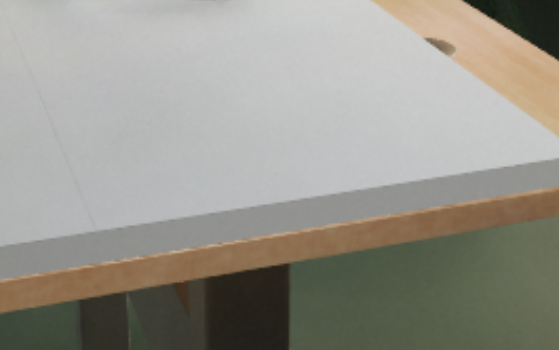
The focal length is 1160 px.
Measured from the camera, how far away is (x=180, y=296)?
0.945 metres

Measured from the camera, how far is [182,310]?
93.8cm

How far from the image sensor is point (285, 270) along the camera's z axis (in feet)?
2.535

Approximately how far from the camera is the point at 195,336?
2.650 ft

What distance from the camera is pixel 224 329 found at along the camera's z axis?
0.776 meters

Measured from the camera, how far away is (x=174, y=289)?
0.959 metres

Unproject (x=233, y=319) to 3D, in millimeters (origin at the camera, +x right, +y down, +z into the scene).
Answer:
(-31, 95, 775)

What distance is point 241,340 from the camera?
78.5 centimetres

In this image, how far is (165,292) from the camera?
99.5 cm

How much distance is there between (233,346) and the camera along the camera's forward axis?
784mm
